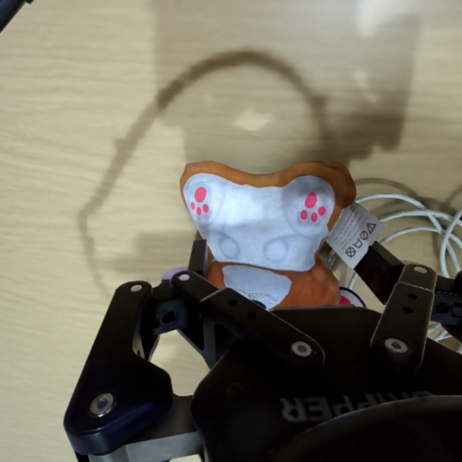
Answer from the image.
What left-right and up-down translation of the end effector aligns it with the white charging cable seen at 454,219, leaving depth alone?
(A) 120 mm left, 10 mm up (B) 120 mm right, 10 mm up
(B)
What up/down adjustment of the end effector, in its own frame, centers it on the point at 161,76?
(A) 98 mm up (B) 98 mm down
(A)
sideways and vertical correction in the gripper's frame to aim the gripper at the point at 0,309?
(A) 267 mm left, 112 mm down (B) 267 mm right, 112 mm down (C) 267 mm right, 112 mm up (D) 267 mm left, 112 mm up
(A)
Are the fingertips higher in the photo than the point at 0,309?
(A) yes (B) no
(A)
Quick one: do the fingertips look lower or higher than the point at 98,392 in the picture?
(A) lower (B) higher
(B)
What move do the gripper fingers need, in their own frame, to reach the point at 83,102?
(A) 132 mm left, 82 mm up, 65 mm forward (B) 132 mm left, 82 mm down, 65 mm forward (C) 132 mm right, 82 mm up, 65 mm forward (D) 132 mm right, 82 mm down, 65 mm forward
(A)
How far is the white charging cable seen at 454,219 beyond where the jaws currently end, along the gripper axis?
11 mm
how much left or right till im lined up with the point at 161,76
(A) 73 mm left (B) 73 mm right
(A)
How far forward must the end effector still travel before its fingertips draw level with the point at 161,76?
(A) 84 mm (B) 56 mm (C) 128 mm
(B)
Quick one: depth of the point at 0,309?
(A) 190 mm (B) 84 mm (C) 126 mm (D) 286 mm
(D)
